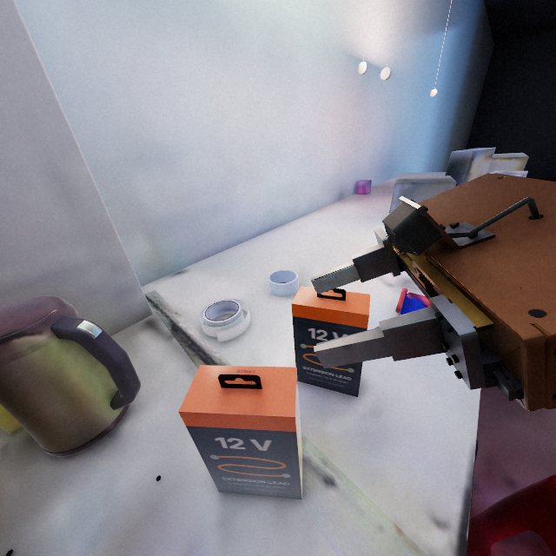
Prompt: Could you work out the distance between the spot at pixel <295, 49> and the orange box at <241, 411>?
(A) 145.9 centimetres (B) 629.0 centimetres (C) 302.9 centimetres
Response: (A) 145.9 centimetres

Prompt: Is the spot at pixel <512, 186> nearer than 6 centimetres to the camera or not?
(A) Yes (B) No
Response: (B) No

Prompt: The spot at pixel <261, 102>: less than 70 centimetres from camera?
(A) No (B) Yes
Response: (A) No

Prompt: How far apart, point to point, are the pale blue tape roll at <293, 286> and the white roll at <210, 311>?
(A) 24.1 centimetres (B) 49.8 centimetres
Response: (A) 24.1 centimetres

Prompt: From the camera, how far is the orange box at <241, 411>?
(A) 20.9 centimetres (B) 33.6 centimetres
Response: (A) 20.9 centimetres

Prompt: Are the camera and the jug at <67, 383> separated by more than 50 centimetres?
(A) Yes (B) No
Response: (B) No

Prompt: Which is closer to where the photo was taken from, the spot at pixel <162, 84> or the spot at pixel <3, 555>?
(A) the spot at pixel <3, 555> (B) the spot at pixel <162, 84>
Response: (A) the spot at pixel <3, 555>

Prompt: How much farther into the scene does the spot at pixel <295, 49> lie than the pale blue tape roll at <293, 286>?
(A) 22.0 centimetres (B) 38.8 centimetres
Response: (B) 38.8 centimetres

